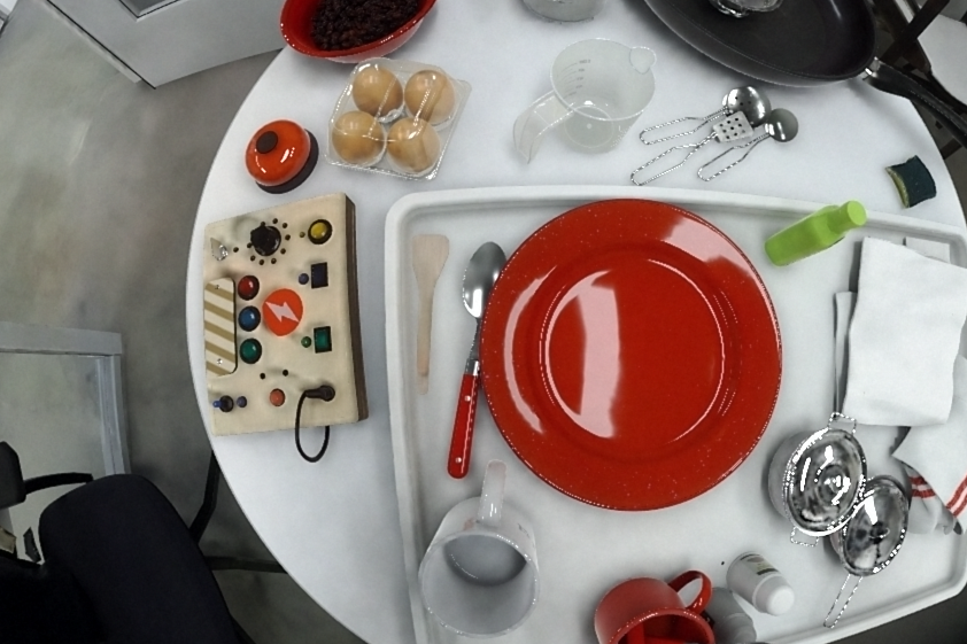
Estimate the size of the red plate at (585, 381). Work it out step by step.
Actual size ≈ 25.7 cm
Opposite edges: (630, 198), (630, 511)
Size in the image = 511 - 198 = 313 px
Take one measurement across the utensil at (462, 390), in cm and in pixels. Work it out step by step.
Actual size ≈ 18.9 cm
Opposite edges: (447, 471), (490, 241)
Size in the image = √((490 - 447)² + (471 - 241)²) = 234 px
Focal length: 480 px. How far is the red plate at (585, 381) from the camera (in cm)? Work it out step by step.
Depth = focal length × actual size / size in the image = 480 × 25.7 / 313 = 39.4 cm
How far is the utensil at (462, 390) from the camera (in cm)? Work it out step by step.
Depth = focal length × actual size / size in the image = 480 × 18.9 / 234 = 38.8 cm
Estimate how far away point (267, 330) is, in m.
0.36
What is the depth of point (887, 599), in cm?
42.9
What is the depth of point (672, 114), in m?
0.40
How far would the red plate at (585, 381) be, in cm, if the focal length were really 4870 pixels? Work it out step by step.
Depth = focal length × actual size / size in the image = 4870 × 25.7 / 313 = 399.9 cm
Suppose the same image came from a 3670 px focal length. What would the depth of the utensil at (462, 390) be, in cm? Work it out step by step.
Depth = focal length × actual size / size in the image = 3670 × 18.9 / 234 = 296.4 cm
